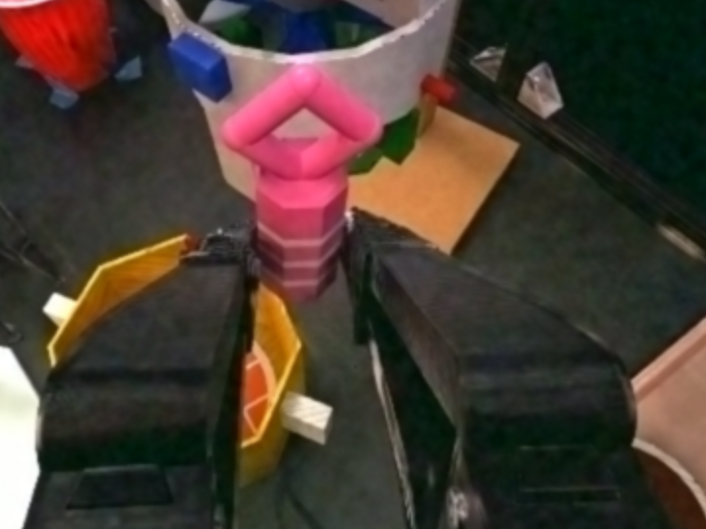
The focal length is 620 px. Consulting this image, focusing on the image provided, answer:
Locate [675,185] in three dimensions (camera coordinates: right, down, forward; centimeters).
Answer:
(22.2, -5.8, 46.3)

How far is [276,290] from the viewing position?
144 millimetres

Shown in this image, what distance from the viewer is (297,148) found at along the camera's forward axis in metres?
0.12

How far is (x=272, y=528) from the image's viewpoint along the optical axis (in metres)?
0.36

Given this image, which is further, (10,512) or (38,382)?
(38,382)

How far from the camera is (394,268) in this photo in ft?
0.35

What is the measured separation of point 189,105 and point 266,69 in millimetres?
327

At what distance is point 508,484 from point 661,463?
0.35m

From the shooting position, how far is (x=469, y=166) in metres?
0.46

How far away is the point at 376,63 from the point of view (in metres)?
0.20

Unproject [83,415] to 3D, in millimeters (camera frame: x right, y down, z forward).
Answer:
(-31, 17, 68)

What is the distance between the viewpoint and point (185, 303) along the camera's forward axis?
0.09 m

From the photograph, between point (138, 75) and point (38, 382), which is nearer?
point (38, 382)

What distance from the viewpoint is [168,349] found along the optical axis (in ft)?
0.26

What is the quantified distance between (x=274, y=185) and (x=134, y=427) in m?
0.06

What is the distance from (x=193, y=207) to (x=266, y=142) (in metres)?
0.36
